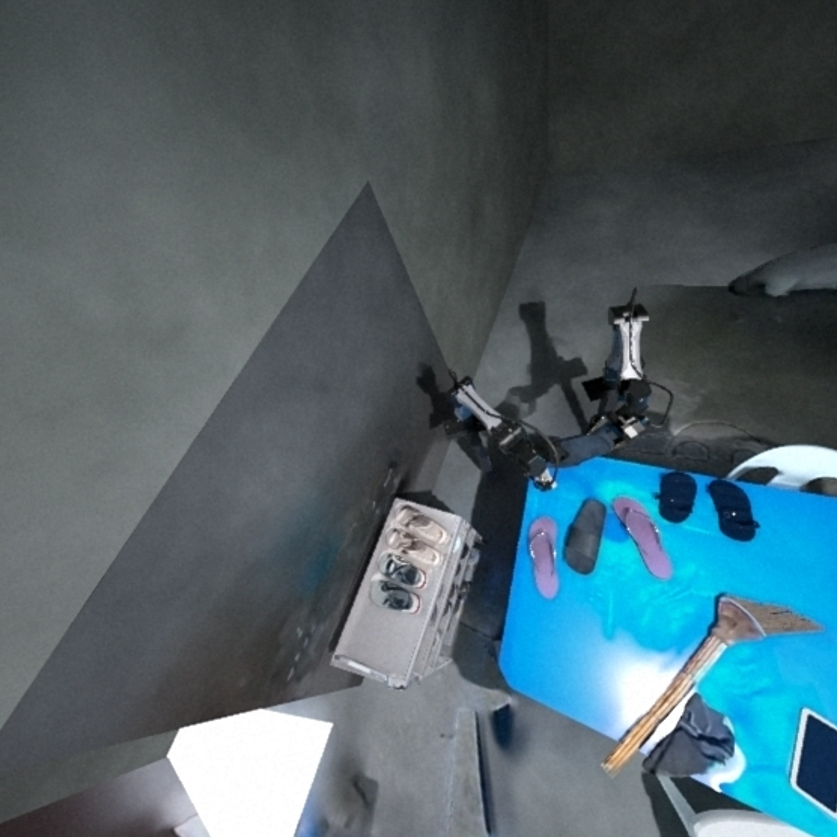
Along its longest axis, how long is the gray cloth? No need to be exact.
20 centimetres.

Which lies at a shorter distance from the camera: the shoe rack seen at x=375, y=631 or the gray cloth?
The gray cloth.

